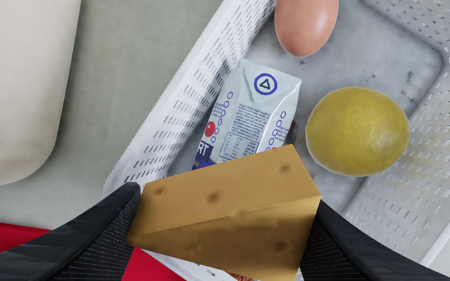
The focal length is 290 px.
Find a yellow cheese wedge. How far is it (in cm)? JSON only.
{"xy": [238, 198], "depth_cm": 10.5}
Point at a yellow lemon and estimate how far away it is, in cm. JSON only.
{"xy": [342, 140], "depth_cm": 16.8}
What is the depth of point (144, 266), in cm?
22.9
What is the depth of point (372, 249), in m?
0.080
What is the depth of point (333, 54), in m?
0.219
